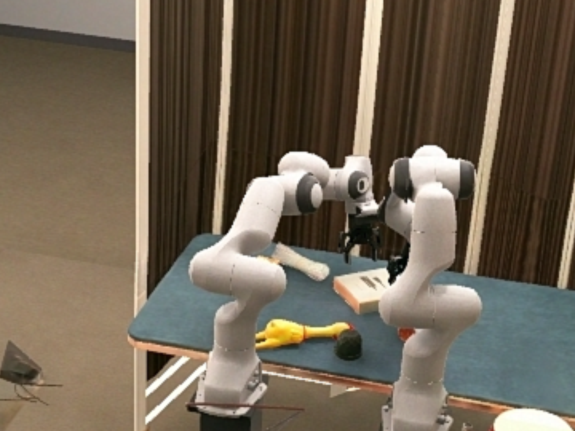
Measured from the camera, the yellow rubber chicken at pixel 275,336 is 11.7 feet away.
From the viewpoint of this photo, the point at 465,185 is 10.3 feet away.
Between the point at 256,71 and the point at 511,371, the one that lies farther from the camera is the point at 256,71.
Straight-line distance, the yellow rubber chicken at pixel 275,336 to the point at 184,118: 2.9 feet.
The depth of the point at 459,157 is 14.5 feet.
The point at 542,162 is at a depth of 13.7 feet.
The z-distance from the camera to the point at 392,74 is 13.7 feet.
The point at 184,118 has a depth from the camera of 13.3 feet.
